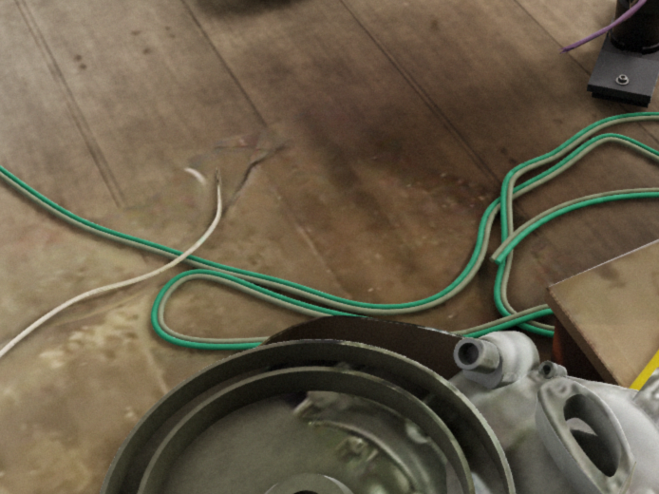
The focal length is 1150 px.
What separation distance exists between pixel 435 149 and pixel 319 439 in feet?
1.778

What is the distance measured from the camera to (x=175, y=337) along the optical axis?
3.781ft

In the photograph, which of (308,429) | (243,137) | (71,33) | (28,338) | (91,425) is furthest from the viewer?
(71,33)

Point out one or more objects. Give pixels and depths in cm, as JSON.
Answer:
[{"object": "green cable coil", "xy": [217, 275], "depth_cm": 120.3}]

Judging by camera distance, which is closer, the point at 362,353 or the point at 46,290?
the point at 362,353

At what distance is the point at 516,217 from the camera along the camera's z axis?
123.5 centimetres

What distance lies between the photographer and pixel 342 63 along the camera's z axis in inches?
56.31

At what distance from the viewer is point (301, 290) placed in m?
1.182

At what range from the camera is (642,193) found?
1235 mm

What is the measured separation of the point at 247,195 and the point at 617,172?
41.3 centimetres

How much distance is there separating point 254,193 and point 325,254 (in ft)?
0.411

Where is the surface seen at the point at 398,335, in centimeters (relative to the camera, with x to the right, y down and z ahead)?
(5.7, 7.4, 95.5)

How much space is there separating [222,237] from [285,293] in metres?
0.109

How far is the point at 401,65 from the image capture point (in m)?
1.420

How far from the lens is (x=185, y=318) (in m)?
1.174

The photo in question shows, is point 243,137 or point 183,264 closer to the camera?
point 183,264

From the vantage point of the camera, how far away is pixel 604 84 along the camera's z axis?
4.353ft

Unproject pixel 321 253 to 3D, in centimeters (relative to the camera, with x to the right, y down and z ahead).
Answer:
(-0.9, 0.7, 122.0)
